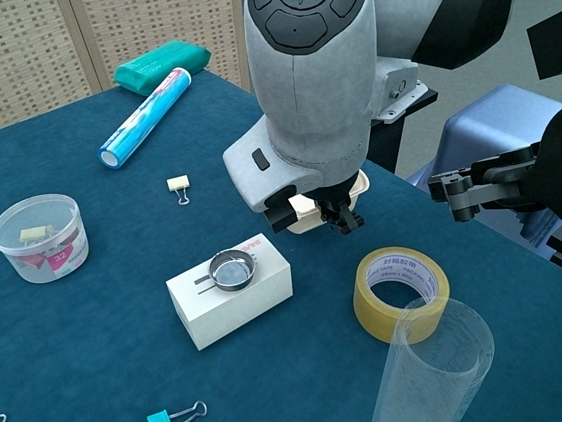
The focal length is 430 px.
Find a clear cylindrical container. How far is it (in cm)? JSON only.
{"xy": [426, 359], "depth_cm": 36.2}
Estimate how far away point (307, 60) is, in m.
0.244
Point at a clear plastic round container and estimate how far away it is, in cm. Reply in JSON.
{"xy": [35, 271], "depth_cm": 53.5}
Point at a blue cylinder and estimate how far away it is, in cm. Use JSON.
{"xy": [155, 112], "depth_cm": 79.2}
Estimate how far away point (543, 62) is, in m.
0.201
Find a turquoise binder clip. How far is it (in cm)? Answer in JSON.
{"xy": [161, 417], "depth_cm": 41.7}
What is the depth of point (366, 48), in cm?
25.6
